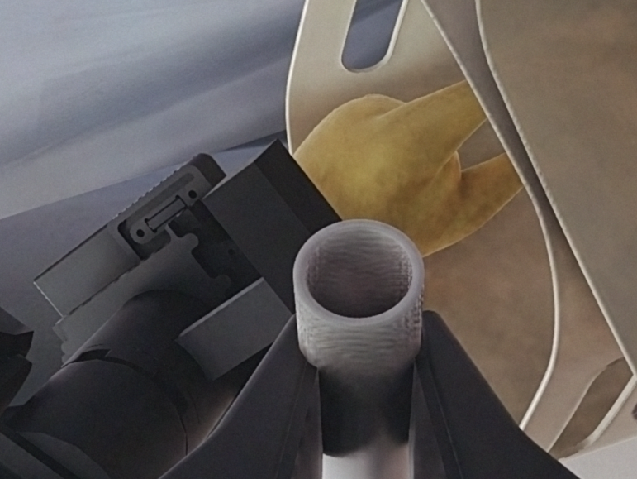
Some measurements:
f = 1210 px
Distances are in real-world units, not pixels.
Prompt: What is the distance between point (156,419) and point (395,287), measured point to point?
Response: 313 mm.

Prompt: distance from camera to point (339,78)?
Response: 637 mm.

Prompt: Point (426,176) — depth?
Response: 539 mm.

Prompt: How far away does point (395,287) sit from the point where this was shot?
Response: 107 mm.

